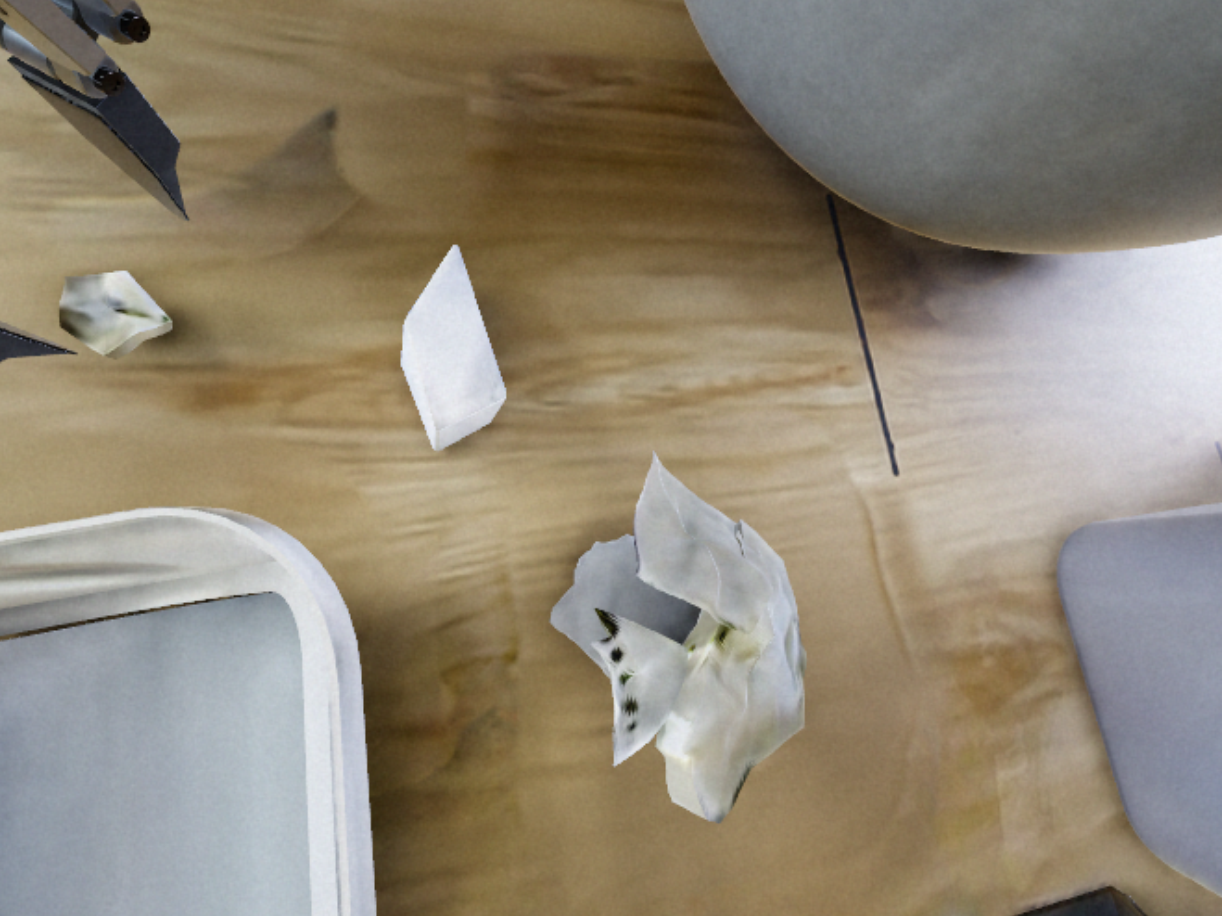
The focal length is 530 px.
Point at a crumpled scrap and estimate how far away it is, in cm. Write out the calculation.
Pixel: (690, 625)
Edge pixels: (613, 736), (765, 541)
Size in the image = sqrt((765 - 613)^2 + (736 - 541)^2) = 247 px
Real size ≈ 8.9 cm
Distance from the camera = focal length * real size / size in the image = 530 * 8.9 / 247 = 19.1 cm
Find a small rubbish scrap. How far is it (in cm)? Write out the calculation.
Pixel: (123, 306)
Edge pixels: (80, 340), (138, 283)
Size in the image = sqrt((138 - 80)^2 + (340 - 283)^2) = 81 px
Real size ≈ 3.5 cm
Distance from the camera = focal length * real size / size in the image = 530 * 3.5 / 81 = 22.9 cm
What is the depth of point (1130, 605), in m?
0.298
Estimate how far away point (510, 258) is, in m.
0.314
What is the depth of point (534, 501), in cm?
28.1
